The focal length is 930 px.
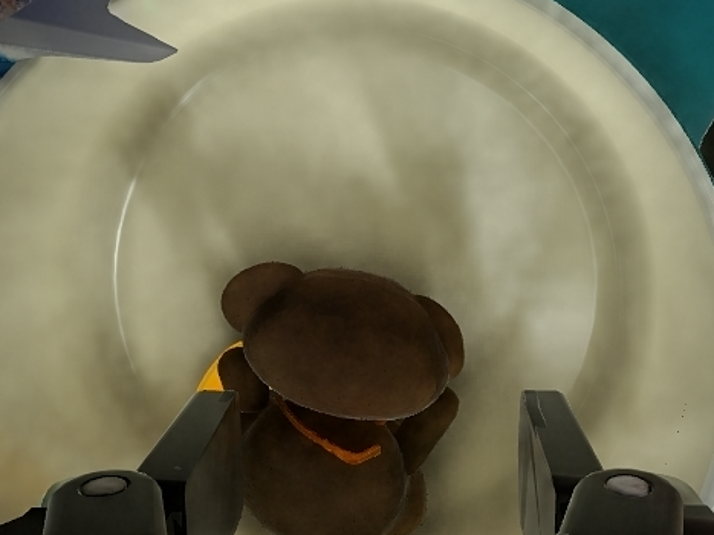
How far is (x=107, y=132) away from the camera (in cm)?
18.4

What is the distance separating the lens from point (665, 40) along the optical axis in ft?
0.43

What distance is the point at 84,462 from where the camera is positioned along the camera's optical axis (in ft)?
0.60

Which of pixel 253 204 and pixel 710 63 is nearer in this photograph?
pixel 710 63

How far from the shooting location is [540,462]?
12.7 cm

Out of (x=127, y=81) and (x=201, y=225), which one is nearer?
(x=127, y=81)

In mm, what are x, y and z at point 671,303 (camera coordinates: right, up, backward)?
(56, -6, -165)

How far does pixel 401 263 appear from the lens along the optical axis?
193 millimetres

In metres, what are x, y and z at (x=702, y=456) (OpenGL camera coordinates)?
(0.053, -0.029, -0.141)

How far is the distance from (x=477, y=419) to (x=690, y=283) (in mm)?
62

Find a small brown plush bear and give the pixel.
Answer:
(347, 453)

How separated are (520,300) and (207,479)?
8.5 cm

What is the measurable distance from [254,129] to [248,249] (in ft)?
0.08

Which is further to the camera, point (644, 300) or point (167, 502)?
point (644, 300)

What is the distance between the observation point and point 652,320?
17.8 cm

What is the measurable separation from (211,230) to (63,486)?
0.09 m

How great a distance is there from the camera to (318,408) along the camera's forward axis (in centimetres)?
17.1

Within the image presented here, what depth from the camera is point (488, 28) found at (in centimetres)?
17.1
